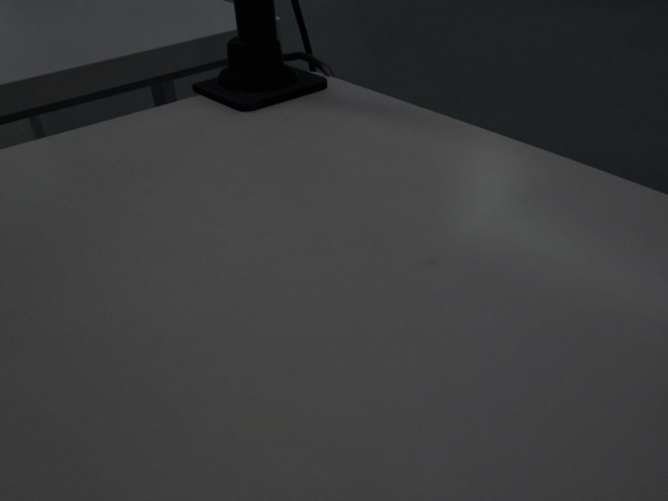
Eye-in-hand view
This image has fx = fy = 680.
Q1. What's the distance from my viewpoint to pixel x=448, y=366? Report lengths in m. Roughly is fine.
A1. Approximately 0.23 m.

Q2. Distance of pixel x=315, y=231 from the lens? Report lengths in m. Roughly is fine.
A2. About 0.31 m.

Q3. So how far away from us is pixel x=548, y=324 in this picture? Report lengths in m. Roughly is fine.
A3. The camera is 0.25 m from pixel x=548, y=324.

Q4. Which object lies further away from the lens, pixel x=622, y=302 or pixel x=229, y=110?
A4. It would be pixel x=229, y=110.

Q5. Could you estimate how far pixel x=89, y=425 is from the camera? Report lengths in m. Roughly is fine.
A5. Looks like 0.22 m.

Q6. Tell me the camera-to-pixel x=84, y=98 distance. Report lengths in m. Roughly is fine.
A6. Roughly 0.63 m from the viewpoint.

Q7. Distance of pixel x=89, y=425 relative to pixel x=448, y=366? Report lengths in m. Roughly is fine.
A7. Somewhere around 0.12 m.

